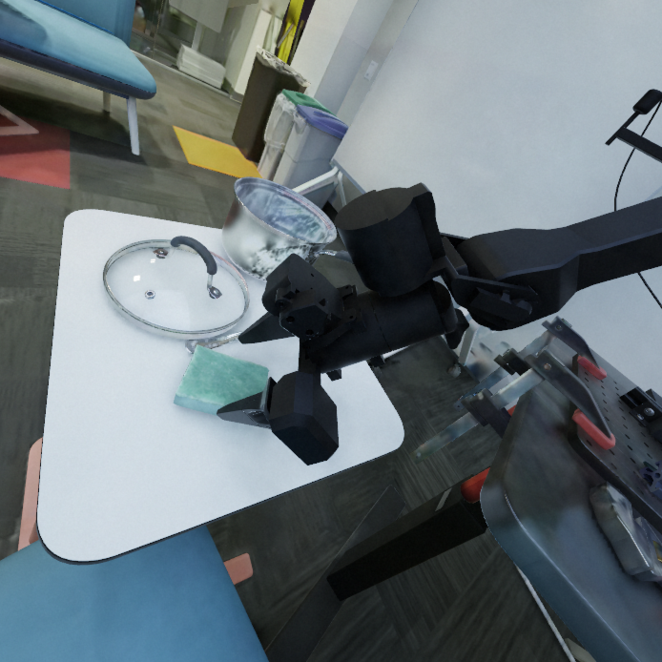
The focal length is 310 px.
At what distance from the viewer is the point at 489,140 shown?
1.25 meters

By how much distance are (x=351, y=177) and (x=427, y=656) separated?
202.9cm

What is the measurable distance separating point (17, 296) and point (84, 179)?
76.7 centimetres

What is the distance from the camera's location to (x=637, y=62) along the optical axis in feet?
2.93

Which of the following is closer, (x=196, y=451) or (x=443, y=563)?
(x=196, y=451)

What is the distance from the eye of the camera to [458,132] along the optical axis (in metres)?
1.35

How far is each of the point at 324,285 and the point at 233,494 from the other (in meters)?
0.19

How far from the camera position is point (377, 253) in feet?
0.66

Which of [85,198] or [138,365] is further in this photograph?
[85,198]

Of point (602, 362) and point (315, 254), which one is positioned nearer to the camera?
point (315, 254)

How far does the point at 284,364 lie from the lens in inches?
15.76

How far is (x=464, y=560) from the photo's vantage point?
112.2cm

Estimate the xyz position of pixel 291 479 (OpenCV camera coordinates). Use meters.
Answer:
(-0.037, 0.128, 0.317)

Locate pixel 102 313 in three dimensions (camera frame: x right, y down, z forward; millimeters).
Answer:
(-232, -25, 320)

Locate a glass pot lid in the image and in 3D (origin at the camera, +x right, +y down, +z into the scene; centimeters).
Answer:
[214,289], at (-14.3, -5.9, 37.8)

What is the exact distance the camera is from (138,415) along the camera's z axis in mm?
282

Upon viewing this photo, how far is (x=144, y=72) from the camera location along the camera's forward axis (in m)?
1.39

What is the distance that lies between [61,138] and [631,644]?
89.51 inches

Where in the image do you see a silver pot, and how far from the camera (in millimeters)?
(249, 236), 427 millimeters
